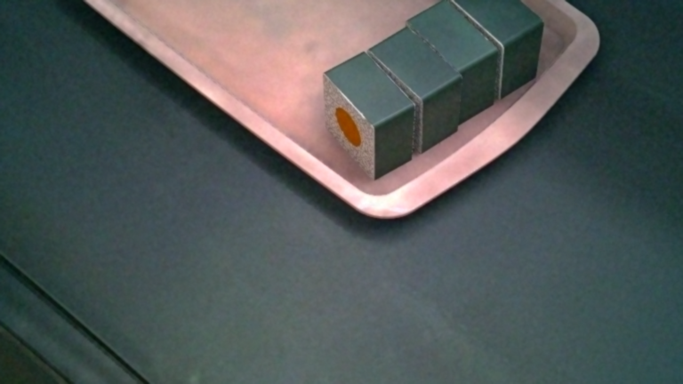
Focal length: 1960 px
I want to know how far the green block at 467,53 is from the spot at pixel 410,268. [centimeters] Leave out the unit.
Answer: 9.5
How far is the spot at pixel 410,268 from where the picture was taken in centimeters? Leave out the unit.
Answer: 81.3
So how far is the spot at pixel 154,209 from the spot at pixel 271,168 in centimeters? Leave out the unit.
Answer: 5.4
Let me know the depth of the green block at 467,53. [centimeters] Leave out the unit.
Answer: 83.1
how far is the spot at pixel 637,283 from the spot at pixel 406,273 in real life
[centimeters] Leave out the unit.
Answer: 9.5
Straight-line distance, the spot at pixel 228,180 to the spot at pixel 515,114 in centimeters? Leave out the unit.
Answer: 12.7
